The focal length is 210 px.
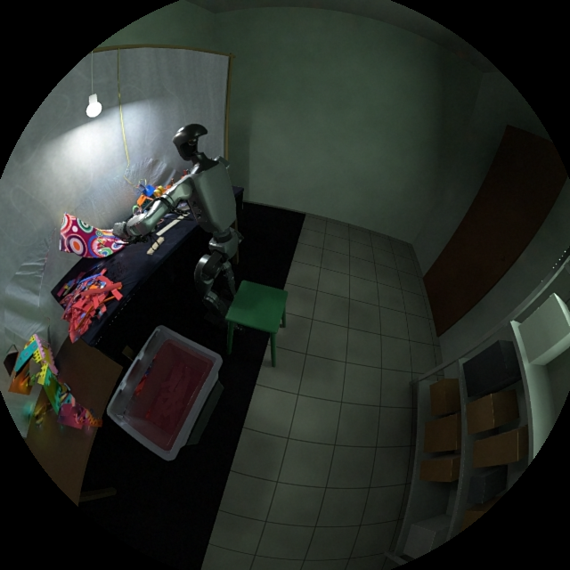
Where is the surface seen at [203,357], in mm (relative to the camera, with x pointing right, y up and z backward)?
(-363, -323, -846)

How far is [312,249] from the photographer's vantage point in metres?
2.160

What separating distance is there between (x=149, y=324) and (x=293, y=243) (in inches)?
62.72

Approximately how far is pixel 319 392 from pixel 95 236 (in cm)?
164.0

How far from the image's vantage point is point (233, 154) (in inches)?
87.42

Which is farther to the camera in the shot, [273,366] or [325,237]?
[325,237]

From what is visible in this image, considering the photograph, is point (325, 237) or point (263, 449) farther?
point (325, 237)

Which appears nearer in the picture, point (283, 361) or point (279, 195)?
point (283, 361)

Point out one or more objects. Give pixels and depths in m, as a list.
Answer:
- plastic basket [134,374]: 0.718 m
- storage basket [170,351]: 0.883 m
- multicoloured craft scraps [92,420]: 0.500 m
- green stool [254,310]: 1.080 m

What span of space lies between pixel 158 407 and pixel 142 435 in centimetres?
17.1

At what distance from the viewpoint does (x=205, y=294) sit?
1.123 meters

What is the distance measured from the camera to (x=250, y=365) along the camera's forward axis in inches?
51.74

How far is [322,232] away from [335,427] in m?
2.022

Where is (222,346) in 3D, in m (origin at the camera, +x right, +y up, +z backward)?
(-0.438, -0.431, -1.372)

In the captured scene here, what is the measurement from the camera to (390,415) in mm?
1145

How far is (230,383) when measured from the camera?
1215 millimetres

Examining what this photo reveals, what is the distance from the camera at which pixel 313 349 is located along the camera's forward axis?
4.744 feet

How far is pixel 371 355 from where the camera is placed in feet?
4.757
